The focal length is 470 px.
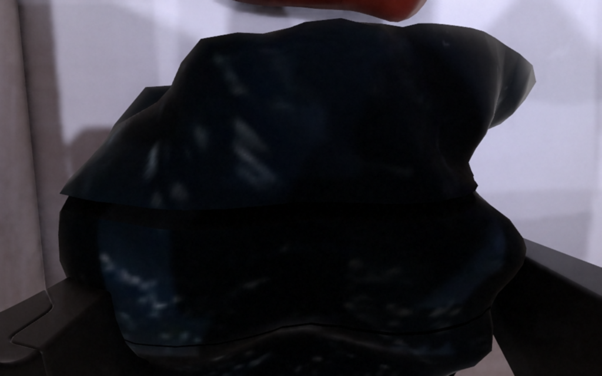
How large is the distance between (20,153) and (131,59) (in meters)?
0.049

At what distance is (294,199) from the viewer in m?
0.068

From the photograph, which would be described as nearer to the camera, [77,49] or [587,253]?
[77,49]

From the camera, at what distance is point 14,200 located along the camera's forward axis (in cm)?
15.5

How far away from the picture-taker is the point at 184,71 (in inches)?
2.78

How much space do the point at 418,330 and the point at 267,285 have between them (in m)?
0.027

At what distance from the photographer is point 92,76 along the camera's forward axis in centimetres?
16.4

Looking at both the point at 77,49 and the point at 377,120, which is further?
the point at 77,49

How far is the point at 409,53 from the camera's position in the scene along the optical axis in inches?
2.81

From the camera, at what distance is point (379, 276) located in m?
0.072

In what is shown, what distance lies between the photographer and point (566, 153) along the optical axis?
7.45 inches

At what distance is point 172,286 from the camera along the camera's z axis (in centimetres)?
6.8

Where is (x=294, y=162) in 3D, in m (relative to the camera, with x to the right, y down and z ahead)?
(-0.001, -0.004, 0.067)

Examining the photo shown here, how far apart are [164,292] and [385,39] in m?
0.049

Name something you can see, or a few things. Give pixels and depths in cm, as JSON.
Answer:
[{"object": "navy speckled cloth", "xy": [232, 167], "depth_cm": 6.5}]

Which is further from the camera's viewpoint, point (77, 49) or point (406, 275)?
point (77, 49)

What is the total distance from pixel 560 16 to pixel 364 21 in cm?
7.6

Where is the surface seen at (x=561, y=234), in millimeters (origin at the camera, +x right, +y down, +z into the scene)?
(107, 19, 195)
